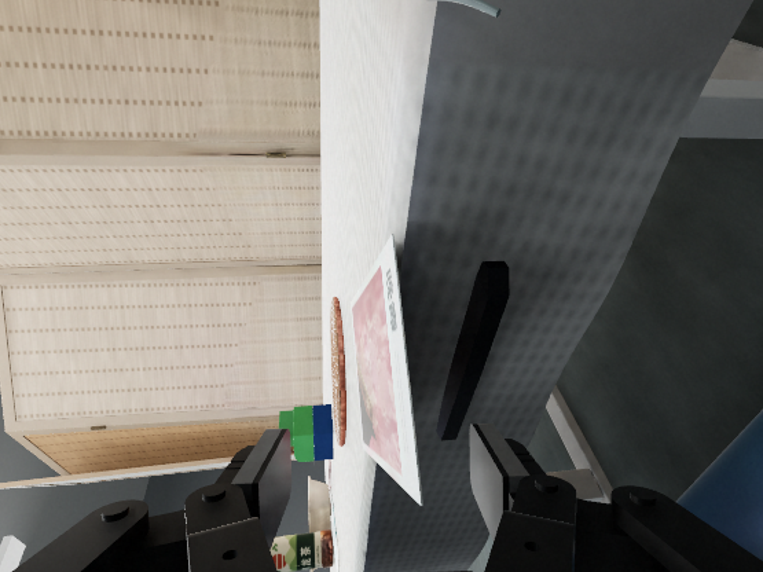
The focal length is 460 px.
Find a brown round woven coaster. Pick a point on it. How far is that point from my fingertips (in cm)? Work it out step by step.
Where the fingertips would meet: pixel (380, 459), depth ≈ 14.5 cm
Brown round woven coaster: pixel (337, 332), depth ≈ 44.3 cm
Ahead = object depth - fingertip depth = 44.3 - 14.5 = 29.8 cm
Right of the fingertips ≈ -4.2 cm
Down from the fingertips ≈ -0.2 cm
Distance = √(ahead² + right² + down²) = √(29.8² + (-4.2)² + (-0.2)²) = 30.1 cm
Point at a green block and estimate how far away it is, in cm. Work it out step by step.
Position in the image: (303, 425)
Edges: (296, 407), (296, 459)
Span in the image = 459 - 407 = 52 px
True span ≈ 8.1 cm
Distance from the camera = focal length · true span / span in the image = 460 · 8.1 / 52 = 71.7 cm
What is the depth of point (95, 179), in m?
1.090
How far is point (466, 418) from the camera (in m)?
0.268
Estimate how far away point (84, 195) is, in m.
1.136
